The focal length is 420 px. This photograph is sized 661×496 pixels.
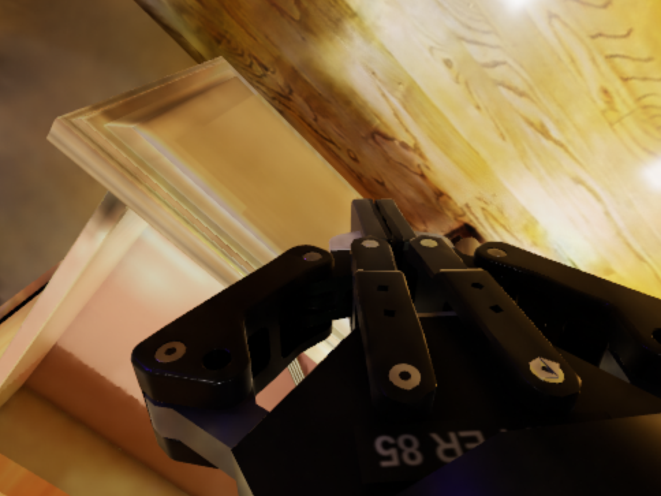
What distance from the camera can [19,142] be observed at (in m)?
0.503

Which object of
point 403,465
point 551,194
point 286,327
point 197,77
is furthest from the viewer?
point 551,194

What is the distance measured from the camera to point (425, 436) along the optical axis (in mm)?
67

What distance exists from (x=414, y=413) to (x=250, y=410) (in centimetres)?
3.2

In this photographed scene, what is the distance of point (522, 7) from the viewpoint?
31.20 inches

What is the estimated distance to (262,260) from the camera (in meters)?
0.187

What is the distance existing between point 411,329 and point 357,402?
18 millimetres

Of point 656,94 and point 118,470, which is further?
point 656,94

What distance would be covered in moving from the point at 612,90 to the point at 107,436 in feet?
3.464

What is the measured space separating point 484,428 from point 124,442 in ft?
1.989

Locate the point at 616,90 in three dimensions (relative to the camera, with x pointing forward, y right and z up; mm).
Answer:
(830, 562, 308)

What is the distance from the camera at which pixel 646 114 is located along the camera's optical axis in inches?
33.08

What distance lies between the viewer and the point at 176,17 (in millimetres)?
939

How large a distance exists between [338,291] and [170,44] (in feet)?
2.976

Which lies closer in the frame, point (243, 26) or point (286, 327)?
point (286, 327)

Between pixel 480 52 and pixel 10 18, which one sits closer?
pixel 10 18

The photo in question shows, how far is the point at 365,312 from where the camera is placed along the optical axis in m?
0.087

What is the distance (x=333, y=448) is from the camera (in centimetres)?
6.6

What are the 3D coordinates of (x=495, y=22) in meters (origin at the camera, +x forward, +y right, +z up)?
(0.814, 0.317, 0.434)

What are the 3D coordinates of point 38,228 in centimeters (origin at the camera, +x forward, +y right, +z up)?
(46.3, -32.4, 2.1)

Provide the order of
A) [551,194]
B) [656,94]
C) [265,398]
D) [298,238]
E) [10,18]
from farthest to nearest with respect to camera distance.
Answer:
[551,194] → [656,94] → [10,18] → [265,398] → [298,238]

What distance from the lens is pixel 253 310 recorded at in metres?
0.095

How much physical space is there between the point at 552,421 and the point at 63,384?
1.898ft
